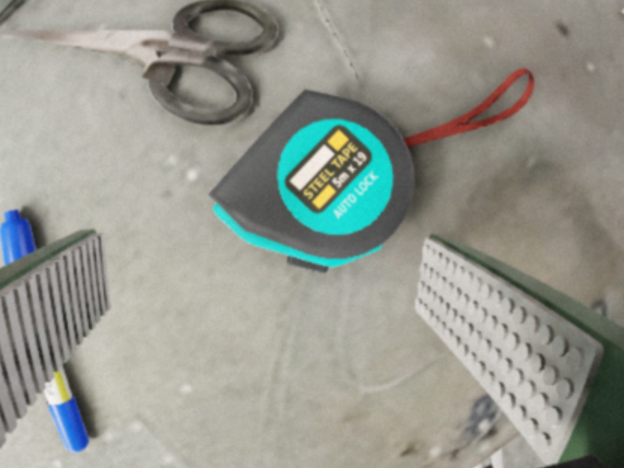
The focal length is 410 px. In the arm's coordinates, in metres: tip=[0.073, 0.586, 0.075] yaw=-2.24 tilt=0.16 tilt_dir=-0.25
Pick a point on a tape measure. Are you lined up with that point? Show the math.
Tape measure: pixel (313, 149)
Spot straight below the gripper: (268, 244)
Error right in the picture ~ 0.018 m
Error up in the picture ~ 0.040 m
Picture right, in the arm's axes = (cos(yaw), sin(yaw)) = (cos(-2.24), sin(-2.24)) = (-0.620, -0.784)
Picture up, in the arm's axes = (-sin(yaw), cos(yaw)) = (0.784, -0.620)
Move = error right * picture right + error up * picture up = 0.018 * (-0.620, -0.784) + 0.040 * (0.784, -0.620) = (0.020, -0.039) m
New position = tip + move = (0.073, 0.586) + (0.020, -0.039) = (0.093, 0.547) m
Distance to move = sqrt(0.020**2 + (-0.039)**2) = 0.044 m
Lined up (within 0.02 m)? 0.044 >= 0.02, so no
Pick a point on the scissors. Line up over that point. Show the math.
Scissors: pixel (112, 42)
Spot straight below the gripper: (268, 244)
Error right in the picture ~ -0.087 m
Error up in the picture ~ 0.108 m
Picture right, in the arm's axes = (cos(yaw), sin(yaw)) = (cos(-2.24), sin(-2.24)) = (-0.620, -0.784)
Picture up, in the arm's axes = (-sin(yaw), cos(yaw)) = (0.784, -0.620)
Move = error right * picture right + error up * picture up = -0.087 * (-0.620, -0.784) + 0.108 * (0.784, -0.620) = (0.139, 0.001) m
New position = tip + move = (0.073, 0.586) + (0.139, 0.001) = (0.212, 0.587) m
Distance to move = sqrt(0.139**2 + 0.001**2) = 0.139 m
Lined up already (within 0.02 m)? 0.139 >= 0.02, so no
